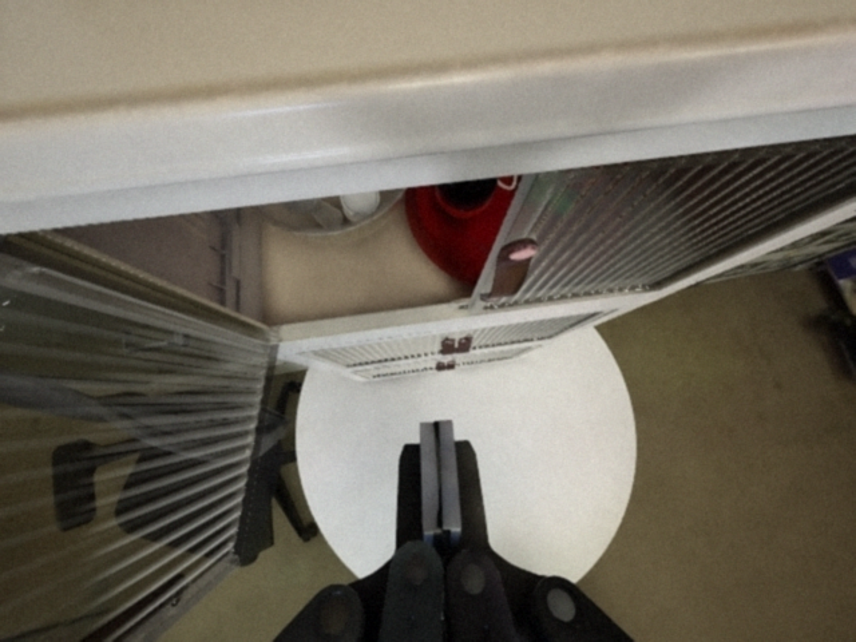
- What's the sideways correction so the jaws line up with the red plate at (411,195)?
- left by 2.3 cm
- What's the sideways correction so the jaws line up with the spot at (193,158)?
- left by 6.4 cm
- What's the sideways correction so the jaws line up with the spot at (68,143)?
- left by 8.7 cm
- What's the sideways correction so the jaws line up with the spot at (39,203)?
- left by 11.8 cm
